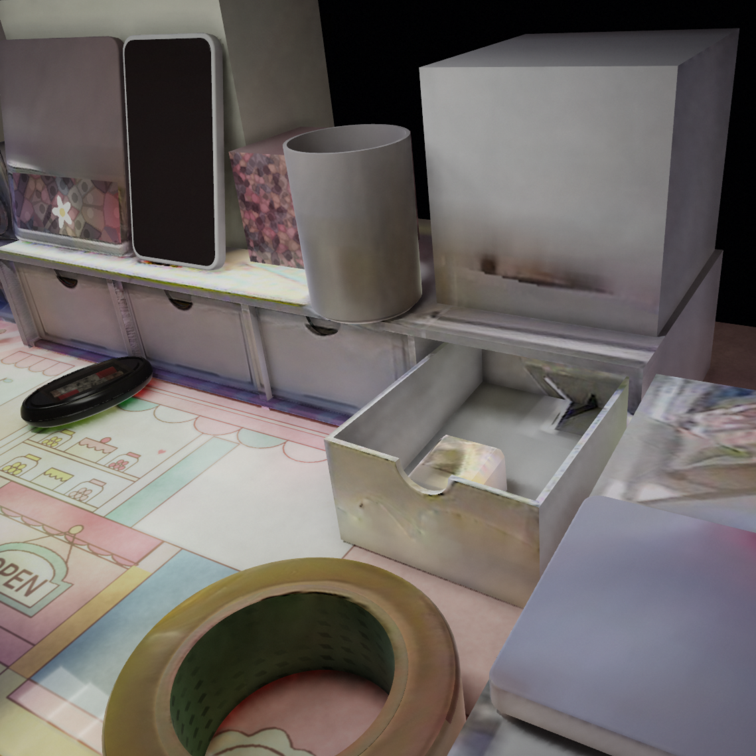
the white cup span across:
2.4 in
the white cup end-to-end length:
4.3 in
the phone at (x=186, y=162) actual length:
5.5 in
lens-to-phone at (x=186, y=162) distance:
18.9 in
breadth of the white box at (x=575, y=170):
6.4 in
